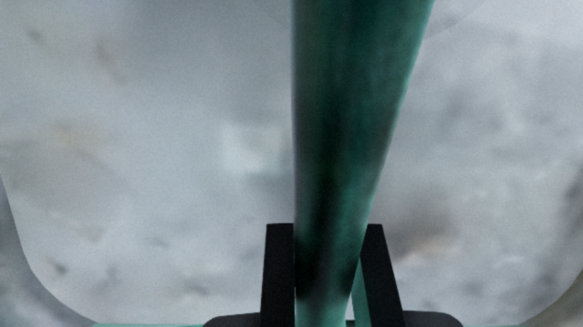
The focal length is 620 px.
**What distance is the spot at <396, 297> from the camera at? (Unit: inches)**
about 4.9 inches

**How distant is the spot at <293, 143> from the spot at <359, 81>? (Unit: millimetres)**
about 25 millimetres

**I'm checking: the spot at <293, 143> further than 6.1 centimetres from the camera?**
yes

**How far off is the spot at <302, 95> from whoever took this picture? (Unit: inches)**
about 3.5 inches

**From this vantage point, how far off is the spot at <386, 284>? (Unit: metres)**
about 0.128 metres

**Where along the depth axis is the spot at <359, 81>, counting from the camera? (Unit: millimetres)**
about 81 millimetres

